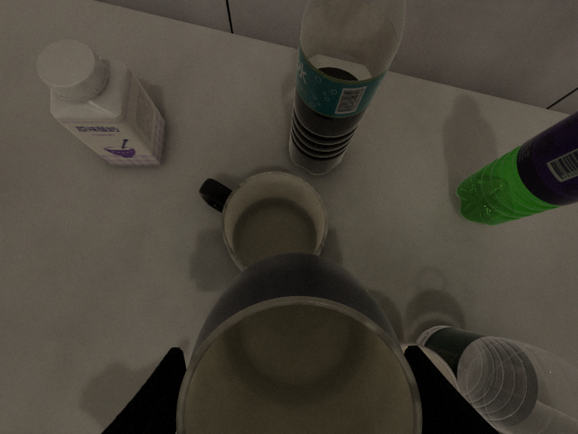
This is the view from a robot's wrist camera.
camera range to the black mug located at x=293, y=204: 31.9 centimetres
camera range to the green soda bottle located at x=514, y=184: 25.1 centimetres
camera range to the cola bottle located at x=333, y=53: 16.7 centimetres
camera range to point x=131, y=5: 37.6 centimetres
